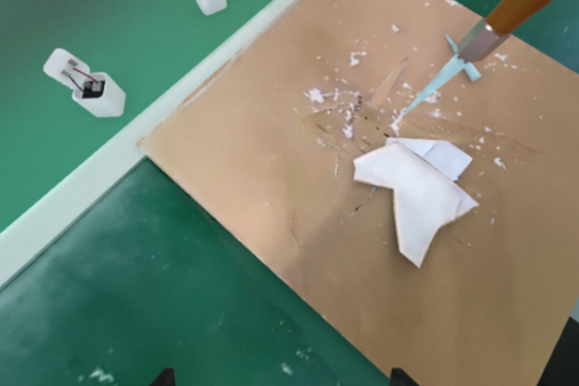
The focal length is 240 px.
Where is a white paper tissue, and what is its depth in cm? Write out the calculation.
Position in the image: (419, 214)
Edges: (363, 155), (439, 228)
Size in pixels = √((439 - 363)² + (228 - 155)²) = 105 px
Actual size ≈ 9.3 cm
Depth = focal length × actual size / size in pixels = 240 × 9.3 / 105 = 21.3 cm
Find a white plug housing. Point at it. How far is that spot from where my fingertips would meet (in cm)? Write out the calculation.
Where the fingertips would meet: pixel (282, 378), depth ≈ 9.1 cm
White plug housing: pixel (94, 99), depth ≈ 22.7 cm
Forward = object depth - fingertip depth = 22.7 - 9.1 = 13.6 cm
Right of the fingertips ≈ -17.3 cm
Down from the fingertips ≈ -15.4 cm
Distance = √(forward² + right² + down²) = √(13.6² + (-17.3)² + (-15.4)²) = 26.9 cm
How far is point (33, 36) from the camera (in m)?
0.288
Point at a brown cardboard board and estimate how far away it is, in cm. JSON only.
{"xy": [444, 329], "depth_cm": 19.5}
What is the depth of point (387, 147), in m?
0.233
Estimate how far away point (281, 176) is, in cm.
22.8
